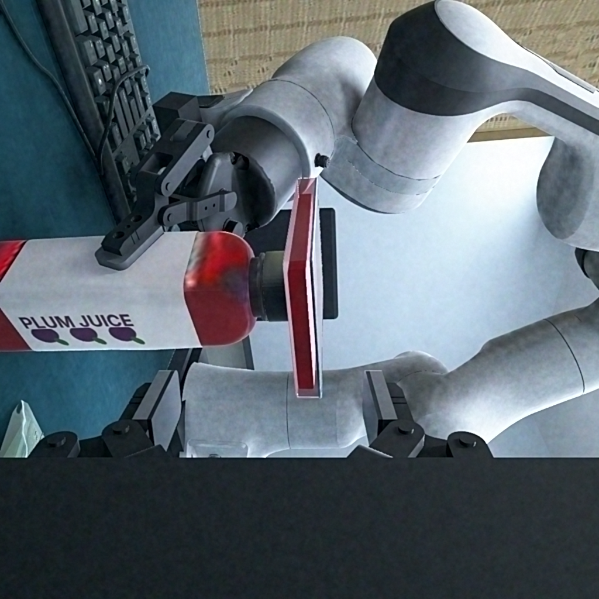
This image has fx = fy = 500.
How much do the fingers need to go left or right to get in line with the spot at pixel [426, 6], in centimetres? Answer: Right by 10 cm
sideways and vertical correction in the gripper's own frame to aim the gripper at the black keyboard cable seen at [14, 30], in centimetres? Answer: Left by 18 cm; up by 16 cm
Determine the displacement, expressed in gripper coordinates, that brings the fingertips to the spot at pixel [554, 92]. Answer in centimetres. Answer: Right by 21 cm; up by 12 cm; forward by 23 cm
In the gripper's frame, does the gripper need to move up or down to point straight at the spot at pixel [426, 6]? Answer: Up
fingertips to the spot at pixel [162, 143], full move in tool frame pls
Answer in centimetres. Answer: Left by 7 cm; up by 9 cm; forward by 14 cm
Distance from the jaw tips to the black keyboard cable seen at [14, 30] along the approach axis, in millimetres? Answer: 199 mm
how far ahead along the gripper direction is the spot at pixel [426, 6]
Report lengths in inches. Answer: 9 in
